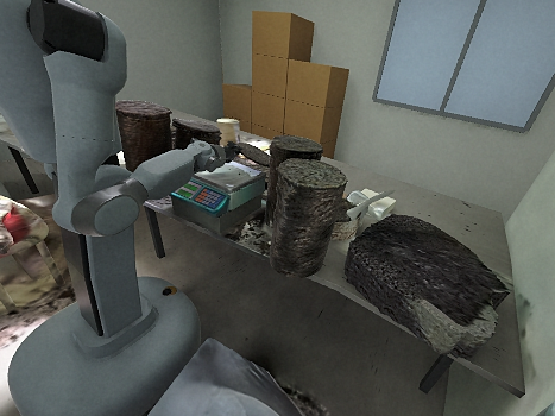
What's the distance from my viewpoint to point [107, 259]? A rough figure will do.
Around 87 centimetres.

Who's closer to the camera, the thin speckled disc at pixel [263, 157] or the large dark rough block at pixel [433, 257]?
The large dark rough block.

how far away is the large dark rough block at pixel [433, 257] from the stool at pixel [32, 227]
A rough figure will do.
Around 175 centimetres.

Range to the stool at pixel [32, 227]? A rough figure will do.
Around 133 centimetres.

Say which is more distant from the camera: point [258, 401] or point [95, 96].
Point [258, 401].

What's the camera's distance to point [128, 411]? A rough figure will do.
Around 95 centimetres.

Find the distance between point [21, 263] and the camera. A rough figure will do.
Around 162 centimetres.

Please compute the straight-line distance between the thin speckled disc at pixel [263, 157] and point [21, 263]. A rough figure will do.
Around 150 centimetres.

